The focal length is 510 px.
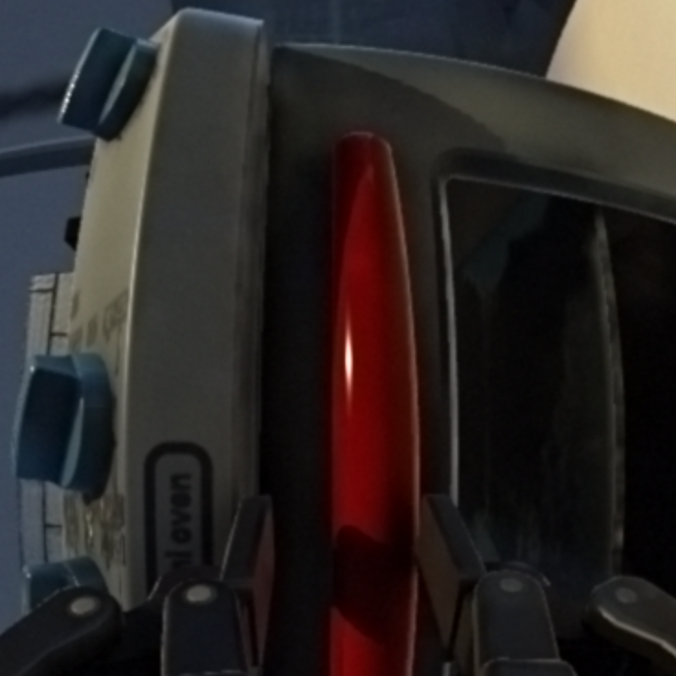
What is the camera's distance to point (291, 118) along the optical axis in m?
0.176

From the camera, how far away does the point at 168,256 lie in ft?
0.419

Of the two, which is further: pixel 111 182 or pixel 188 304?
pixel 111 182

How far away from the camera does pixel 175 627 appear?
0.061 meters

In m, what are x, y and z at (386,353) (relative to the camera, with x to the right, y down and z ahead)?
(0.012, 0.004, 0.130)

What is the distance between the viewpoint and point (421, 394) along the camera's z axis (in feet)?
0.518

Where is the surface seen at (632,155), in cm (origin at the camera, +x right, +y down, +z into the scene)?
(13.0, -8.7, 19.3)

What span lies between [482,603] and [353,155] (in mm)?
135

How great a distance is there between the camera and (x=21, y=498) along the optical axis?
0.346 meters

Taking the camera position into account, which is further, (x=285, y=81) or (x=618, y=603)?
(x=285, y=81)

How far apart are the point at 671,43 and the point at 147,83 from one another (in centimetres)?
39.8

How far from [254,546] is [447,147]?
6.08 inches

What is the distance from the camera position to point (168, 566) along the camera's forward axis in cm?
11.0

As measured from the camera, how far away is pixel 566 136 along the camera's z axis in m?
0.190

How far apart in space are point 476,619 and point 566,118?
0.203 meters

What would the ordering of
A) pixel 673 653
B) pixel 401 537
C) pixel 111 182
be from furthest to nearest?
pixel 111 182 → pixel 401 537 → pixel 673 653

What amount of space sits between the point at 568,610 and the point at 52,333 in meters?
0.418

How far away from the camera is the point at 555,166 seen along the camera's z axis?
0.607ft

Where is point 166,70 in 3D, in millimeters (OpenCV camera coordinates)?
(-52, -87, 141)

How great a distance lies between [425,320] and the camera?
0.163 metres

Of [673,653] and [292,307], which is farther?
[292,307]

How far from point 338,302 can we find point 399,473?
0.049m

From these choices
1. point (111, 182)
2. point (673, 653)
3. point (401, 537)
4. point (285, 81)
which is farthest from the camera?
point (285, 81)
